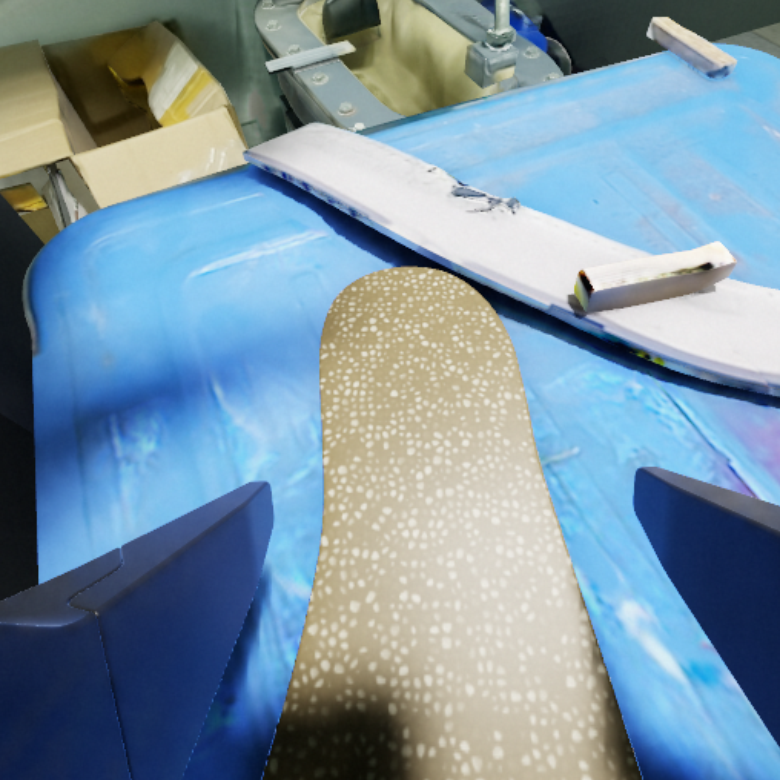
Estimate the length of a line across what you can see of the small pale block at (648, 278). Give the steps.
True span ≈ 5.7 cm
Edge pixels: (576, 293), (736, 261)
Apparent span = √((736 − 576)² + (293 − 261)²) = 163 px
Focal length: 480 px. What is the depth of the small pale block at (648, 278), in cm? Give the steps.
Depth = focal length × true span / apparent span = 480 × 5.7 / 163 = 16.8 cm
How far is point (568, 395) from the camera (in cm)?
16.9
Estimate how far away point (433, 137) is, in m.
0.246
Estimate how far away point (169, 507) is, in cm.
15.1
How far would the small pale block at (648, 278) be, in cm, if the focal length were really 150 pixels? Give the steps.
Depth = focal length × true span / apparent span = 150 × 5.7 / 163 = 5.2 cm
